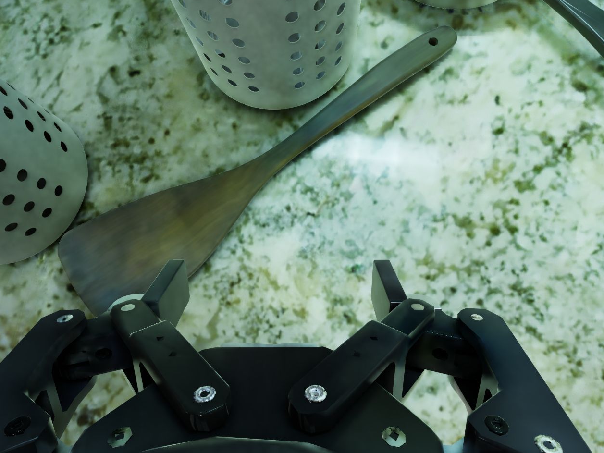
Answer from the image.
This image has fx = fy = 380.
> Q: distance between pixel (159, 245) and the brown wooden spatula at (160, 219) (cm)?
1.9 centimetres
> What's the depth to pixel (138, 197) (cm)?
The depth is 27.0 centimetres.
> Determine whether the brown wooden spatula at (160, 219) or pixel (108, 370) is closer to the camera.
Pixel (108, 370) sits closer.
> Find the depth of pixel (470, 305). I need it in cm.
24.2 centimetres, roughly.
> I want the one farther from the camera, pixel (68, 350) or pixel (517, 67).
Pixel (517, 67).
> Distance of pixel (159, 245) from camera < 10 centimetres?
no
> What's the 3D distance pixel (470, 305) to pixel (517, 67) (cm)?
It's about 17.7 centimetres.
